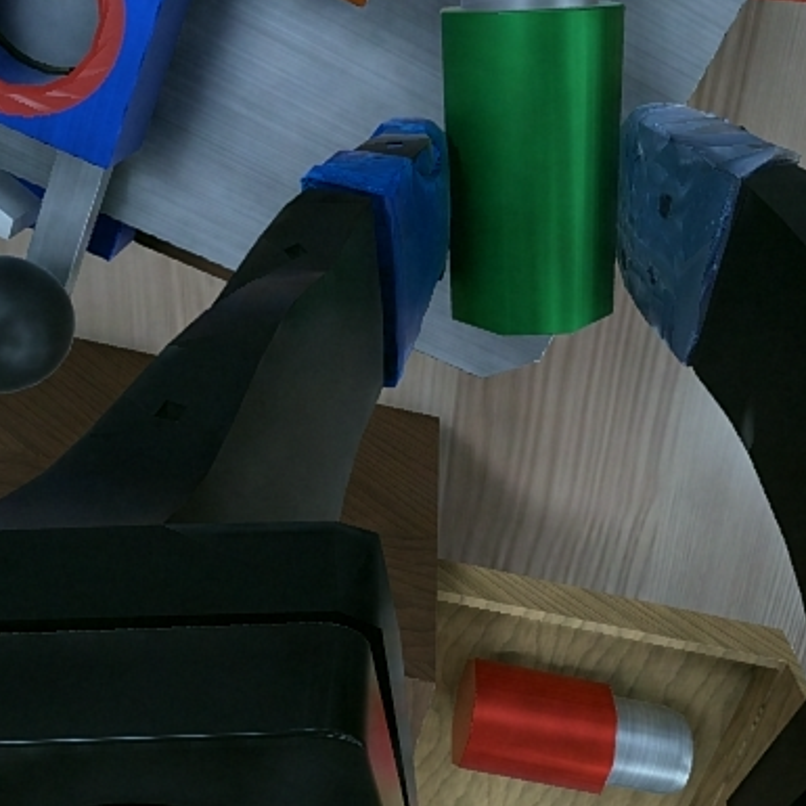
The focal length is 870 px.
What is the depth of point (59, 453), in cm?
24.2
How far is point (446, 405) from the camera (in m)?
0.313
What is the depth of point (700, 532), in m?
0.332
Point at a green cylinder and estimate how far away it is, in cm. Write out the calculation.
Position in the image: (526, 5)
Edges: (444, 72), (621, 72)
Apparent size = 621 − 444 = 177 px
Actual size ≈ 2.2 cm
Distance from the camera = focal length × actual size / apparent size = 870 × 2.2 / 177 = 10.8 cm
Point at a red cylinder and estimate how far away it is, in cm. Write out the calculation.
Position in the image: (589, 725)
Edges: (454, 710), (692, 757)
Apparent size = √((692 − 454)² + (757 − 710)²) = 243 px
Actual size ≈ 6.6 cm
Distance from the camera = focal length × actual size / apparent size = 870 × 6.6 / 243 = 23.6 cm
